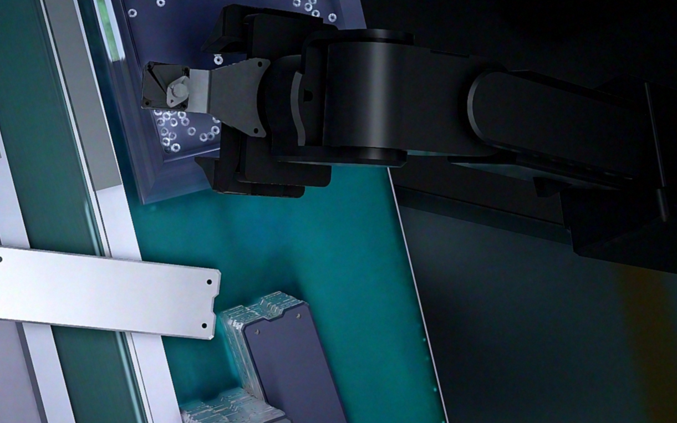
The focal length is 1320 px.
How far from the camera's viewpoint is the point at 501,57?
5.332 feet

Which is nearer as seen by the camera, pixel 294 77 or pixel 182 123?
pixel 294 77

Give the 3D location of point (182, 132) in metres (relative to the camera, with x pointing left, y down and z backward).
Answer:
(0.115, -0.059, -0.975)

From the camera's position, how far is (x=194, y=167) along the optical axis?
3.177ft

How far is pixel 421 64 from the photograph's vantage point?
0.730m

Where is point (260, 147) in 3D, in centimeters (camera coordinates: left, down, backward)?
(4.7, -3.9, -79.9)

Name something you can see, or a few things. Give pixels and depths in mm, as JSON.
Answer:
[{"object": "grey metal plate", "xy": [106, 285], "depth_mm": 939}]

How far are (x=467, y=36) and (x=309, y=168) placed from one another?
32.65 inches

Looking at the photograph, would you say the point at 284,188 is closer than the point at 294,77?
No

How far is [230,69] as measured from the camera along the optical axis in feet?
2.558

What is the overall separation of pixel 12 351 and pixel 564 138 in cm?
51.6

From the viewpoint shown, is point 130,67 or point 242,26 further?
point 130,67

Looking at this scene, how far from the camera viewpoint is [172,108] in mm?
749

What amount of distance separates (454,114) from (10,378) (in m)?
0.501

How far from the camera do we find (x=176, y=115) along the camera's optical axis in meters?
0.974

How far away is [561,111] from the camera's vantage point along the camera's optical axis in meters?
0.781

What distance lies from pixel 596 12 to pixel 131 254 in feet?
2.499

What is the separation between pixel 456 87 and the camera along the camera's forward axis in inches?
29.39
